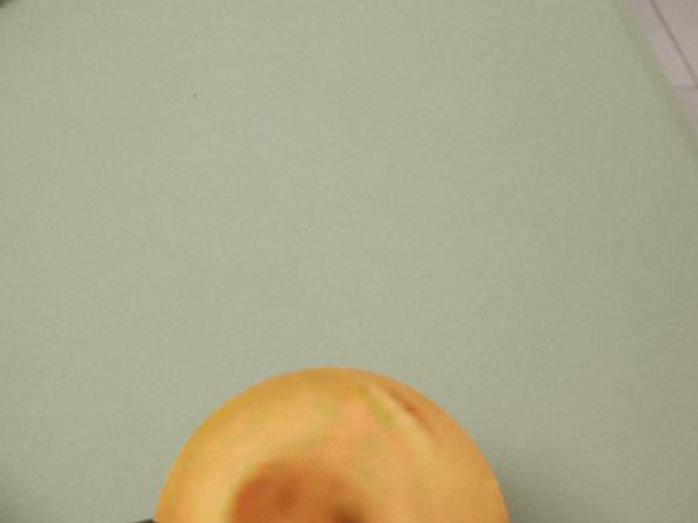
Prompt: Can you tell how far pixel (x=312, y=464) is from the camera? I need it in m.
Response: That's 0.184 metres.

Prompt: Camera distance of pixel (x=317, y=459)? I need it in m.
Response: Depth: 0.185 metres.

Prompt: What depth does the camera see pixel (x=206, y=498) at? I need it in m.
Response: It's 0.183 metres away.

Prompt: Estimate the distance that separates pixel (x=317, y=459) and pixel (x=439, y=441). I need it in m.
Response: roughly 0.031 metres

Prompt: Tell me the distance from the viewpoint to pixel (x=403, y=491). I need it in m.
Response: It's roughly 0.182 metres from the lens.

Prompt: Pixel (x=439, y=441) — depth? I need it in m.
Response: Its depth is about 0.193 metres.

